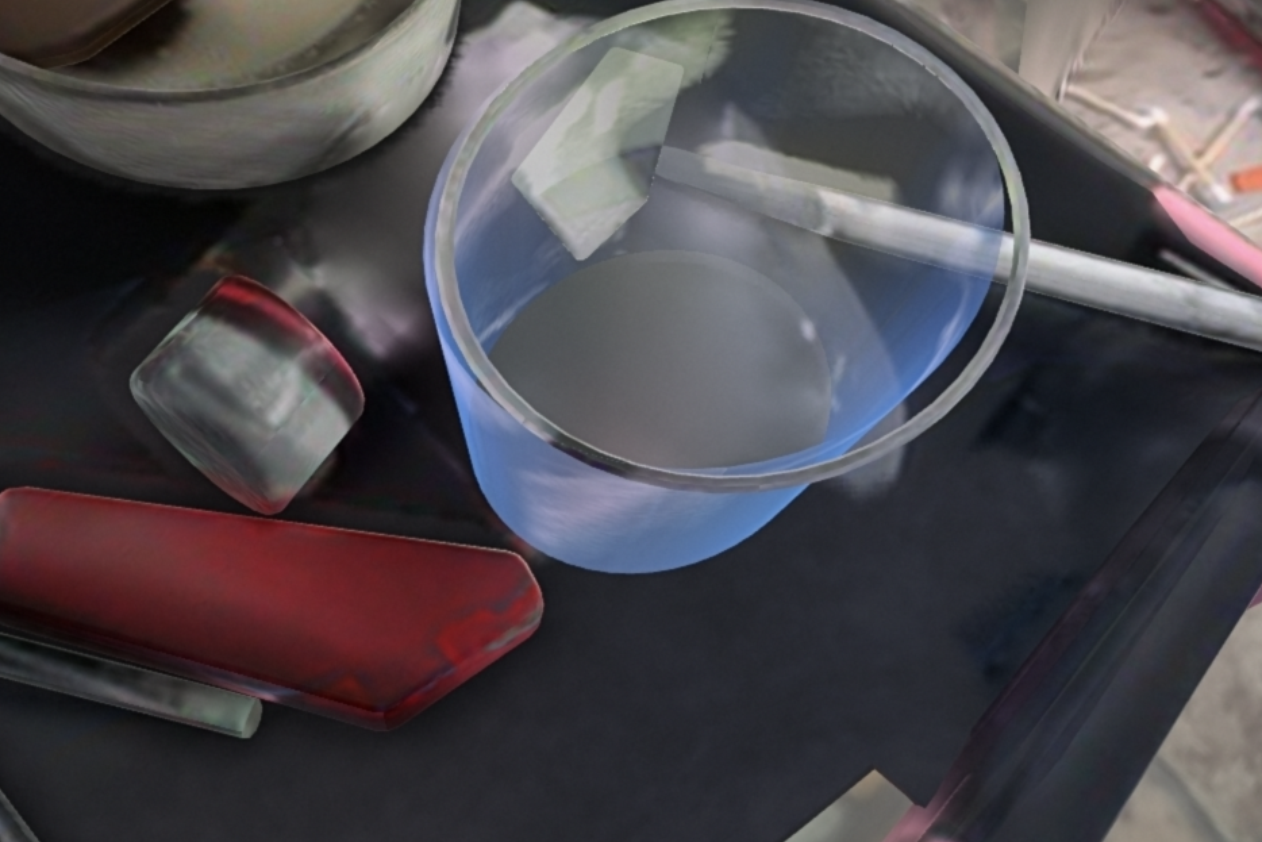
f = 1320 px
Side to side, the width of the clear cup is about 0.098 m.
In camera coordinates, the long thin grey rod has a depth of 0.281 m.
